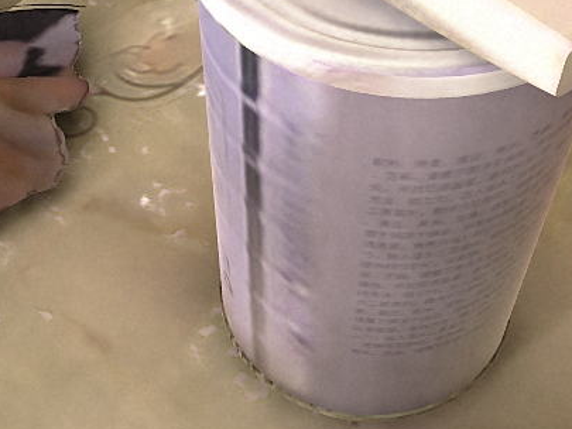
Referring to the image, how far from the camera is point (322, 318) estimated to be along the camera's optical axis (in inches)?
11.41

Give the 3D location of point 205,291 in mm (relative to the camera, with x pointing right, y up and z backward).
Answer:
(-29, -28, -366)

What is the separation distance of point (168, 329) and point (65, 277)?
0.045 meters

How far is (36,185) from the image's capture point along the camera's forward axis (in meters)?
0.379

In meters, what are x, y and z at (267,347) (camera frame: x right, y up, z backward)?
(-0.006, -0.042, -0.324)

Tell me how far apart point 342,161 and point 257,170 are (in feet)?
0.095

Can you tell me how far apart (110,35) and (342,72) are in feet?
0.845

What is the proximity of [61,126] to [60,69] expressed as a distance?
0.075 ft

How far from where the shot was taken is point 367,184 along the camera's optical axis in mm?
236

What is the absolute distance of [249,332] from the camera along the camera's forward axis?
32.9 centimetres

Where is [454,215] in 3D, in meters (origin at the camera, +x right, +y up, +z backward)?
(0.040, 0.000, -0.247)

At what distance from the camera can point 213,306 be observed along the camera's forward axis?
36.2 cm

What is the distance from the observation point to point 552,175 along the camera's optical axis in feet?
0.859

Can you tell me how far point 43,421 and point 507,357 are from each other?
6.20 inches

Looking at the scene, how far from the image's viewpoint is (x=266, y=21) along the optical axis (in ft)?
0.690

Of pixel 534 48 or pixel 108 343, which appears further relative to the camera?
pixel 108 343

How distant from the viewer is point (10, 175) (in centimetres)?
37.5

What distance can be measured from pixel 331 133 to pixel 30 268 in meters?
0.183

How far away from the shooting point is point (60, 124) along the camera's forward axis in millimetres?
412
